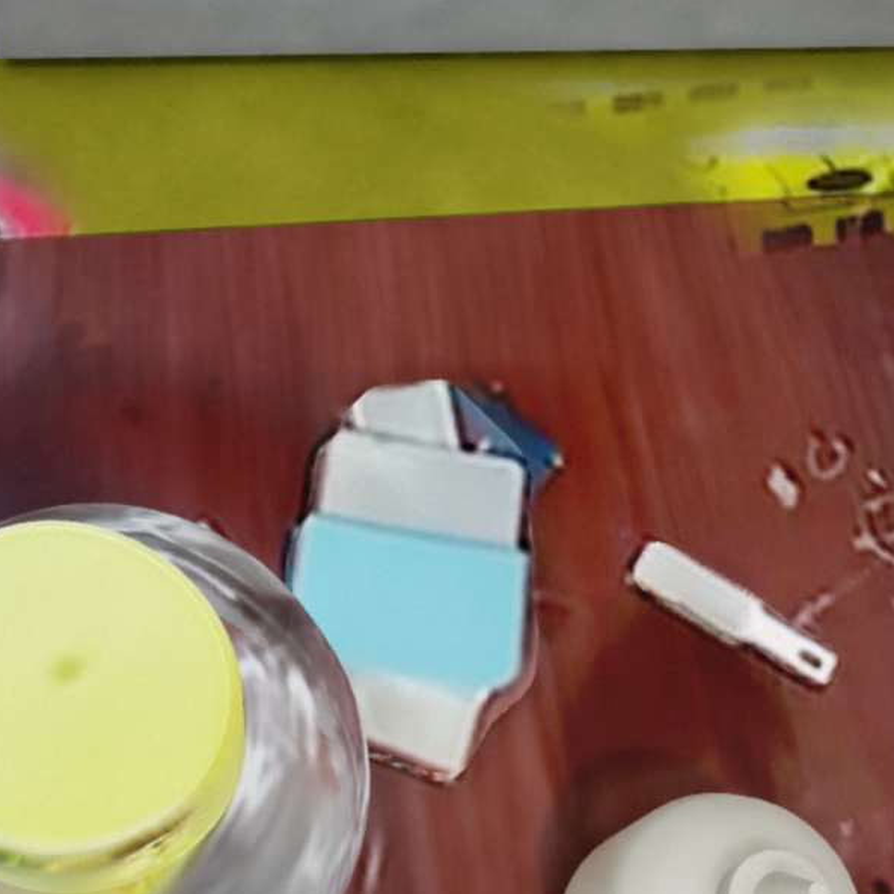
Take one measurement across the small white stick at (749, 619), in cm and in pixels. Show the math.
Real span ≈ 4.0 cm
Edges: (639, 557), (836, 668)
Span in the image = √((836 - 639)² + (668 - 557)²) = 226 px
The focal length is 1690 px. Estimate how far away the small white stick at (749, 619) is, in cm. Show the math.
Distance = focal length · real span / span in the image = 1690 · 4.0 / 226 = 29.9 cm
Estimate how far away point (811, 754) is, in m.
0.299
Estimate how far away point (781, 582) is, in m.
0.312
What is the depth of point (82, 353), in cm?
31.9
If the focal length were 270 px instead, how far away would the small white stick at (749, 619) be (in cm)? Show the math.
Distance = focal length · real span / span in the image = 270 · 4.0 / 226 = 4.8 cm
